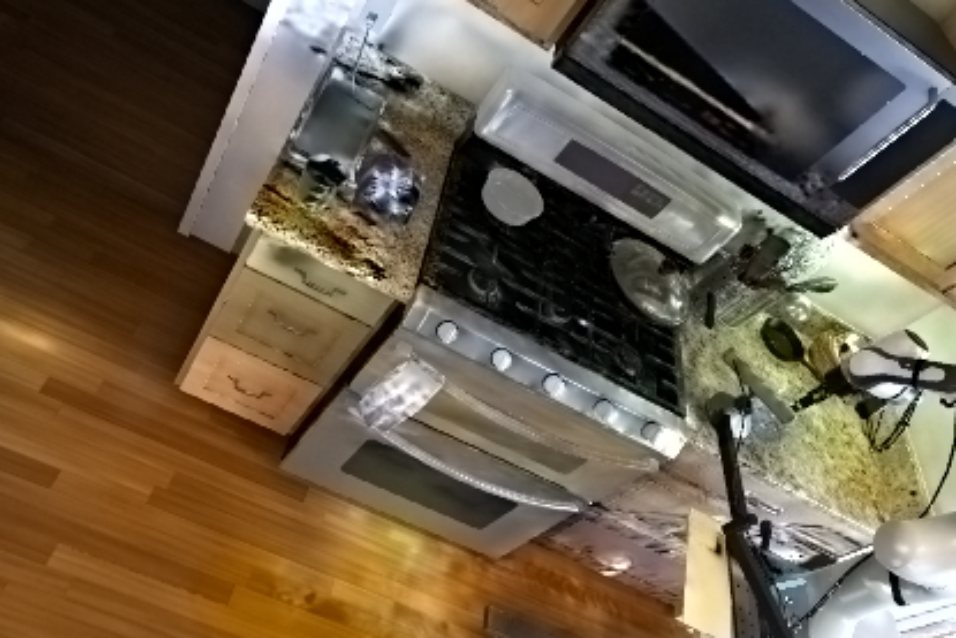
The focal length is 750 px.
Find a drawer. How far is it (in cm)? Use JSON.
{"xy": [302, 346], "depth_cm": 190.3}
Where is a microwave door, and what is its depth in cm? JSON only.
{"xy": [731, 70], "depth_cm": 146.3}
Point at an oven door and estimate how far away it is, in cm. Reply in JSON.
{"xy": [611, 454], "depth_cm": 187.6}
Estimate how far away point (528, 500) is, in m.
1.97
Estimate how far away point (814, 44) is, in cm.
140.2
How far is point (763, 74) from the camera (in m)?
1.46
